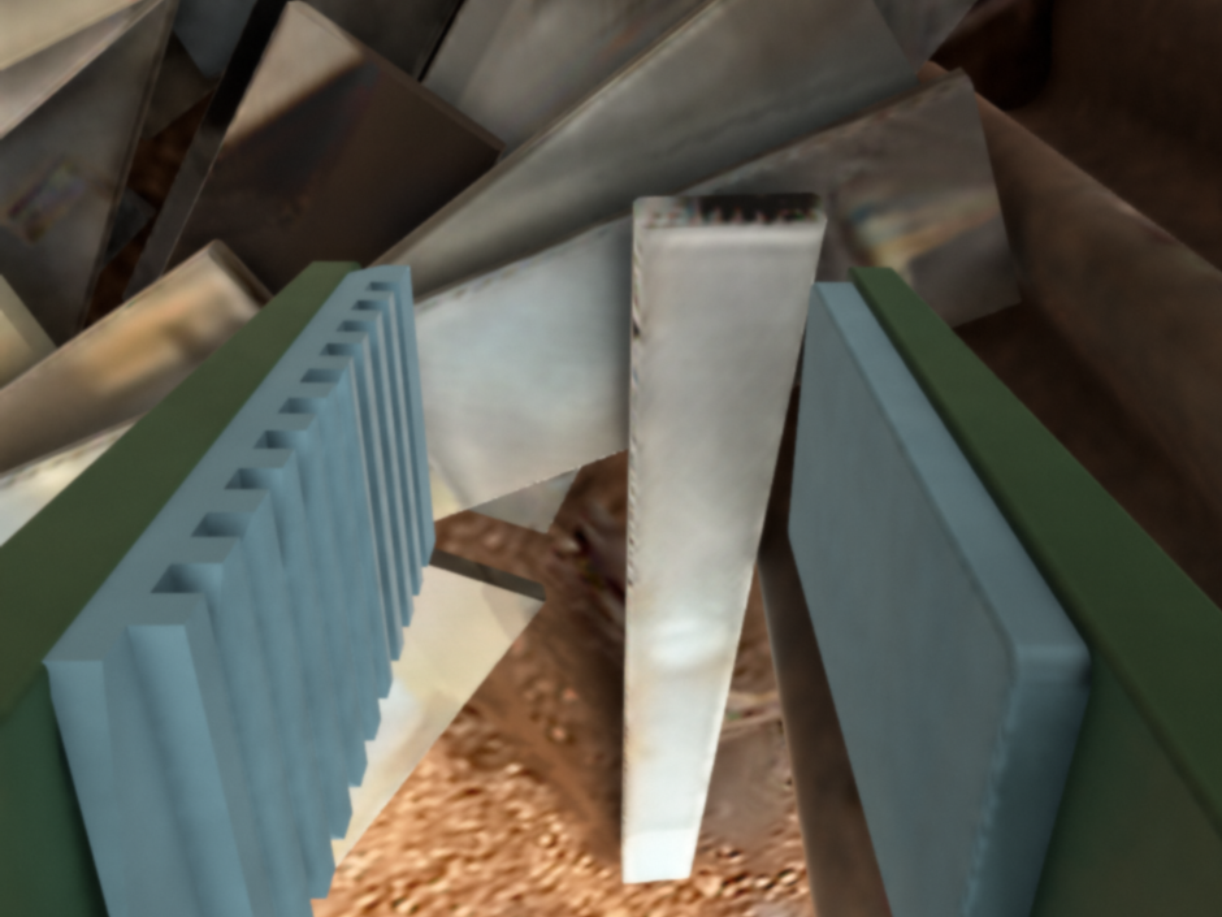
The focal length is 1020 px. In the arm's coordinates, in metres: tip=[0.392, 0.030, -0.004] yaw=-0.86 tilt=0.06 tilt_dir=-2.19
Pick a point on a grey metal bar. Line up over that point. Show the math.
Grey metal bar: at (688, 302)
Spot straight below the gripper: (606, 231)
Error right in the image: about 0.009 m
Error up in the image: about -0.004 m
Image right, in the arm's axes = (cos(yaw), sin(yaw)) = (cos(-0.86), sin(-0.86)) = (0.652, -0.758)
Image up, in the arm's axes = (-sin(yaw), cos(yaw)) = (0.758, 0.652)
Move = error right * image right + error up * image up = 0.009 * (0.652, -0.758) + (-0.004) * (0.758, 0.652) = (0.003, -0.009) m
Target = tip + move = (0.392, 0.030) + (0.003, -0.009) = (0.395, 0.021) m
Distance to move = sqrt(0.003^2 + (-0.009)^2) = 0.009 m
Lined up before the move (within 0.02 m)? 0.009 < 0.02, so yes
